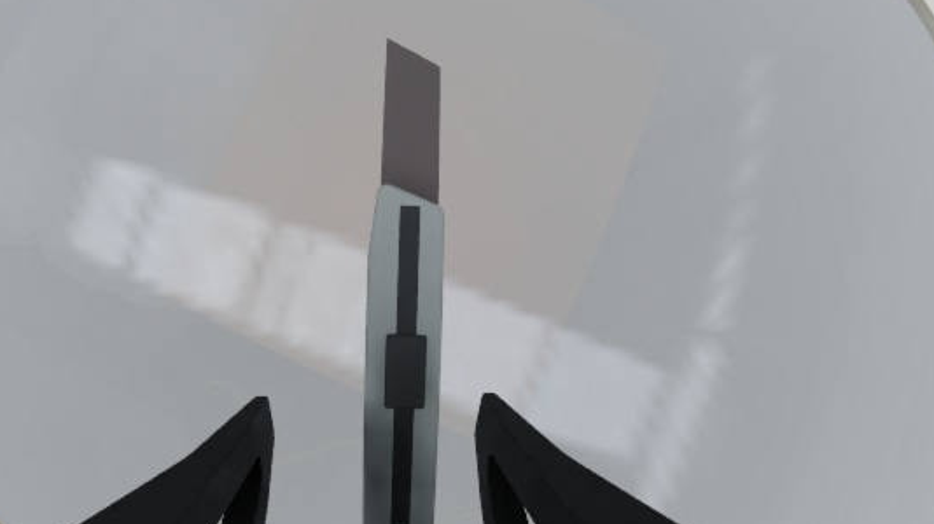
**Is the point at <410, 226> further left than the gripper is?**
No

**Is the point at <439, 243> further left than the gripper is?**
No

**How far does the hand have to reach forward to get level with the point at <439, 243>, in centimetres? Reply in plain English.**
The forward distance from the fingertips along the approach axis to the point at <439, 243> is 4.7 centimetres.

**How far must I push the gripper forward so the fingertips line up with the point at <410, 226>, in centimetres? Reply in plain English.**
Along where the gripper points, the separation between its tips and the point at <410, 226> is 4.9 centimetres.

